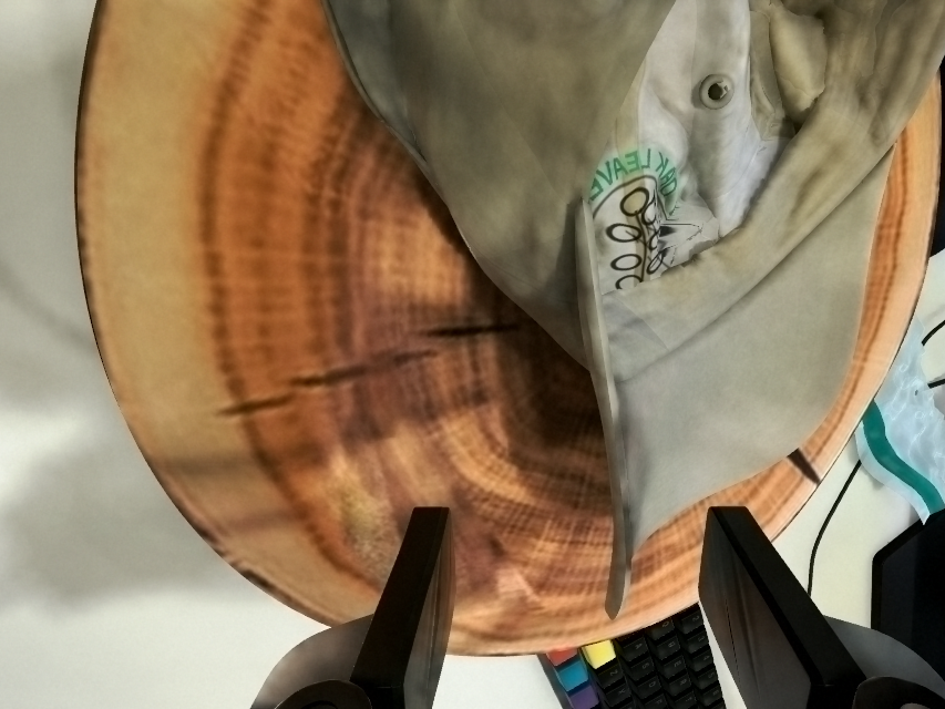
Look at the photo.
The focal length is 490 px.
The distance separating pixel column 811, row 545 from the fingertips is 15 inches.
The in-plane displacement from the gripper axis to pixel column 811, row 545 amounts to 9 inches to the right and 8 inches down.
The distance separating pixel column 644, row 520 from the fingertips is 3 inches.
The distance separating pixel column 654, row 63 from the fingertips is 5 inches.
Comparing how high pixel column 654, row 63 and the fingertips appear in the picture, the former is higher.
